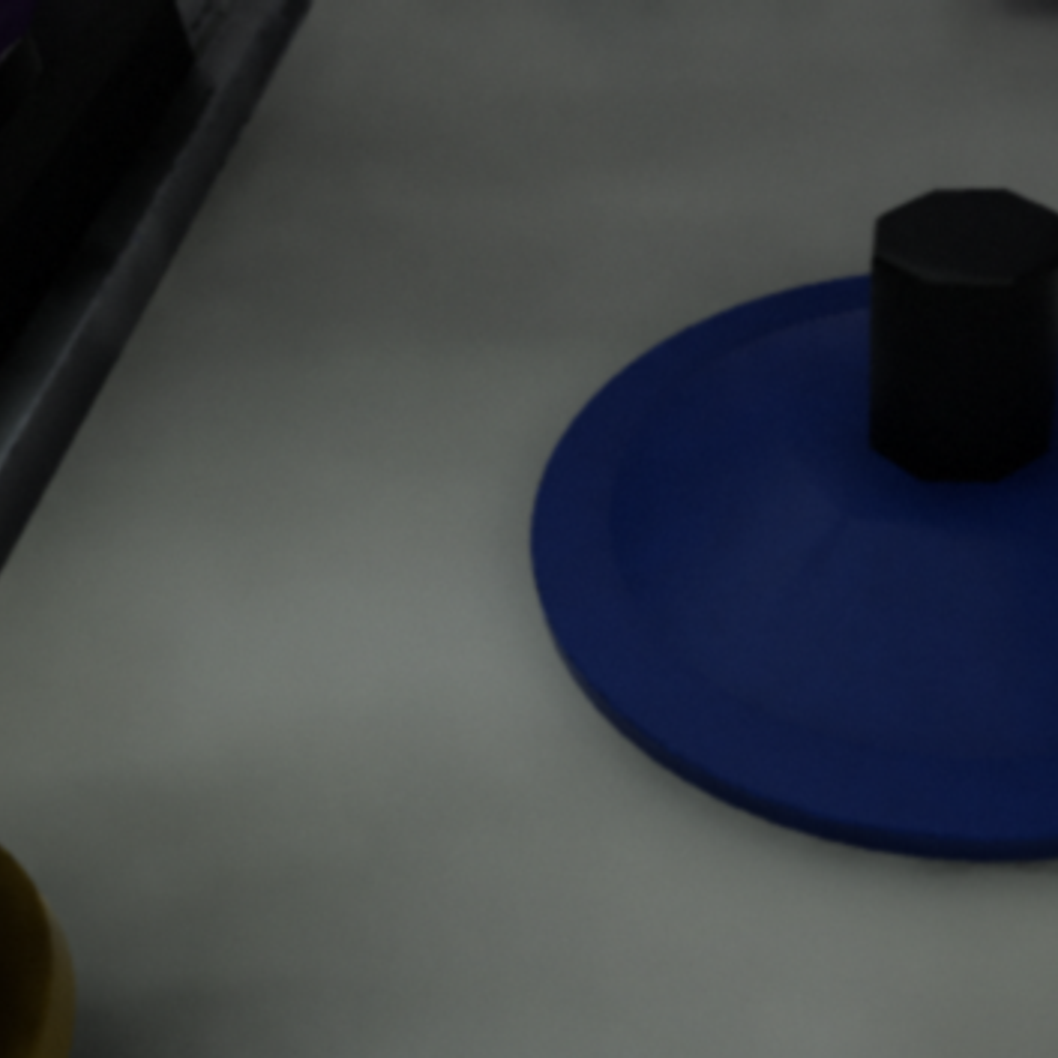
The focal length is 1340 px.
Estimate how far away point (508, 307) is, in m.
0.206
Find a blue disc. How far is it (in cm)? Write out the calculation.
Pixel: (825, 537)
Opposite edges: (975, 189), (975, 862)
Span in pixels = 862 - 189 = 673 px
Real span ≈ 6.9 cm
Depth = focal length · real span / span in pixels = 1340 · 6.9 / 673 = 13.7 cm
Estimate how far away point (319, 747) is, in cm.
14.2
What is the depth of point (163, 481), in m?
0.179
